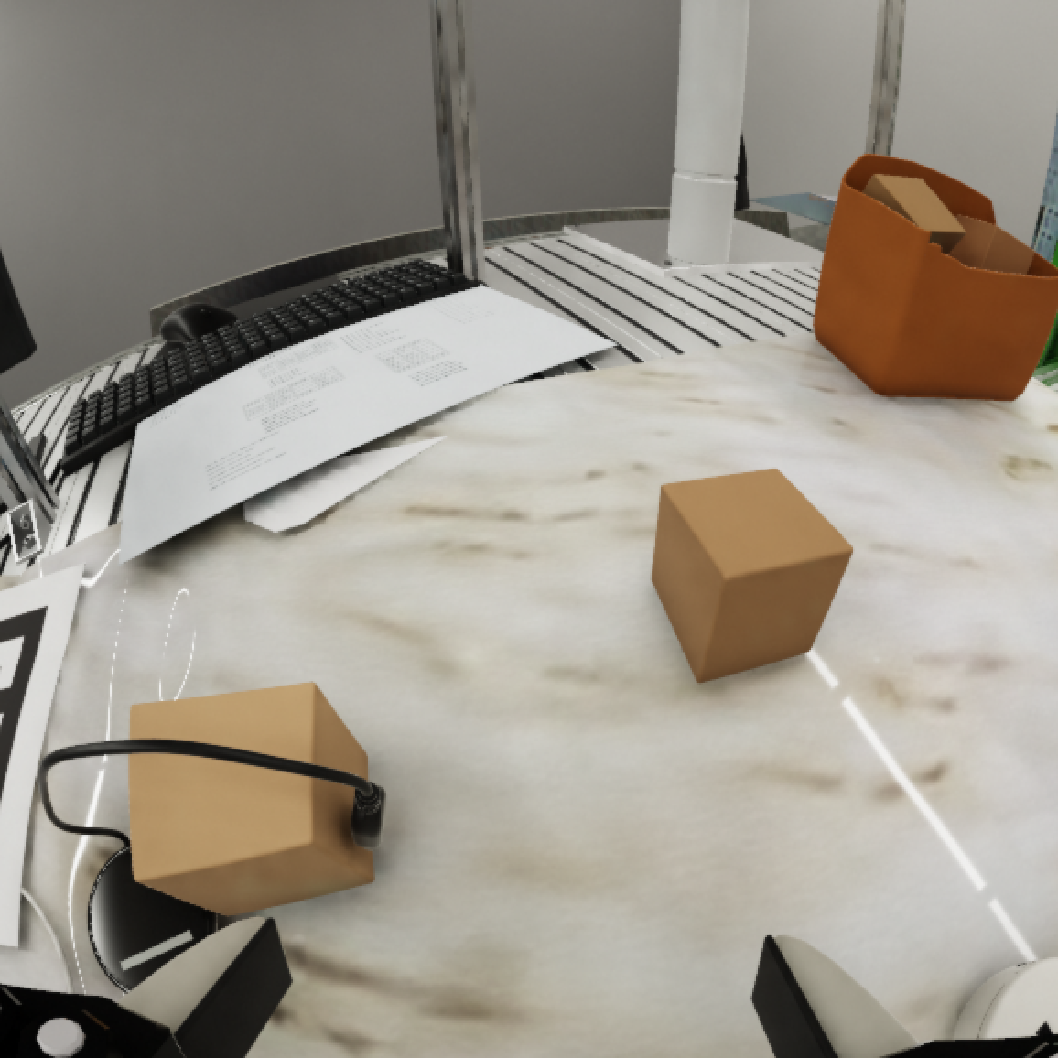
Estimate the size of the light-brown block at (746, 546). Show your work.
Physical size ~ 7.6 cm
Edge pixels: (726, 474), (779, 660)
Size in pixels = sqrt((779 - 726)**2 + (660 - 474)**2) = 193 px
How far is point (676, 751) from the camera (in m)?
0.187
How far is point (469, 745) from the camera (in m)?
0.189
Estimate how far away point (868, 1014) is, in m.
0.048
